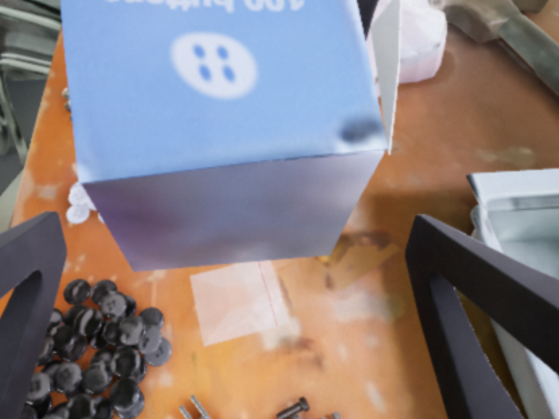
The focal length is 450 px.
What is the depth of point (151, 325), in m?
0.251
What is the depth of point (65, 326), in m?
0.249
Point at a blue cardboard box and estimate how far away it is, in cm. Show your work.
Location: (271, 61)
Opposite edges: (70, 106), (398, 76)
Size in the image = √((398 - 70)² + (106 - 76)²) = 329 px
Actual size ≈ 8.0 cm
Depth = focal length · actual size / size in the image = 450 · 8.0 / 329 = 10.9 cm
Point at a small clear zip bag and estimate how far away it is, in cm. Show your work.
Location: (244, 305)
Opposite edges: (196, 311), (278, 289)
Size in the image = √((278 - 196)² + (311 - 289)²) = 85 px
Actual size ≈ 4.9 cm
Depth = focal length · actual size / size in the image = 450 · 4.9 / 85 = 25.9 cm
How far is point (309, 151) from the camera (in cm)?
10.0
